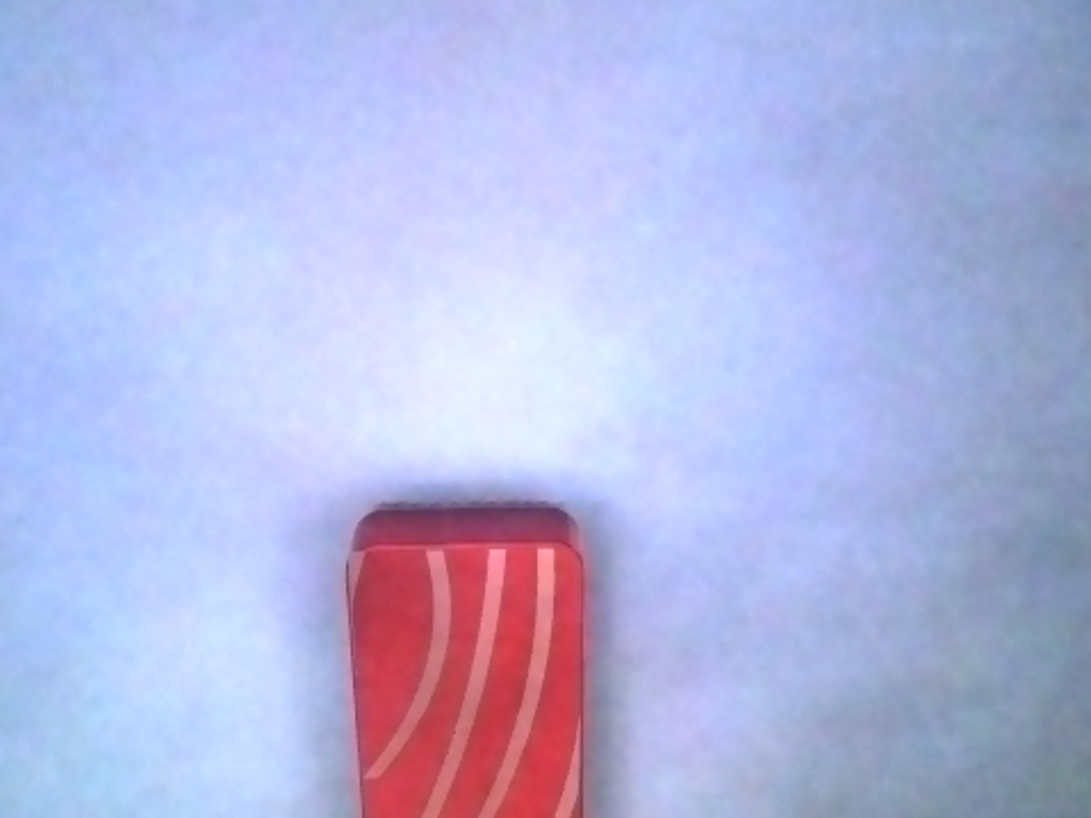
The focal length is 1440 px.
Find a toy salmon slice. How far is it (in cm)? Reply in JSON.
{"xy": [468, 602], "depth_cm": 15.9}
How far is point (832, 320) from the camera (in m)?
0.158
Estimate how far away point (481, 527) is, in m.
0.160
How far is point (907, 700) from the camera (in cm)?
17.9
